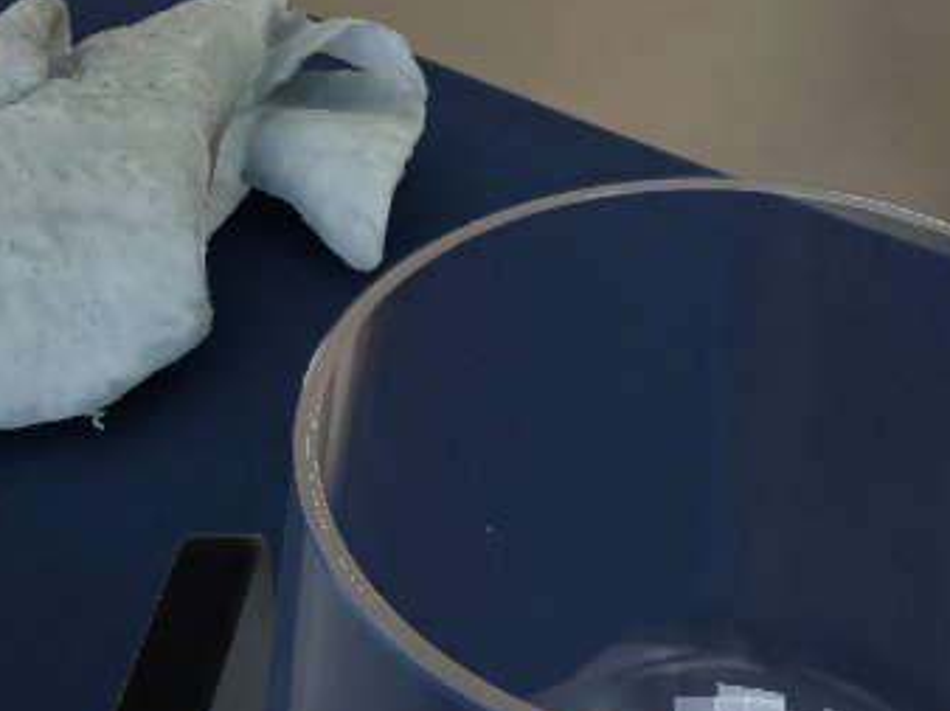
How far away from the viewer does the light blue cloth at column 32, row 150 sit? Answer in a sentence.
Seen from the camera, the light blue cloth lies at a depth of 0.278 m.
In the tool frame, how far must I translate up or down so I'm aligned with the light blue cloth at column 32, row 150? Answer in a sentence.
For the arm to point straight at the light blue cloth at column 32, row 150, its up/down shift in the gripper's frame is 0.018 m down.
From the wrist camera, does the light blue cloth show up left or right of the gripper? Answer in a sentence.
Relative to the gripper, the light blue cloth is on the left.
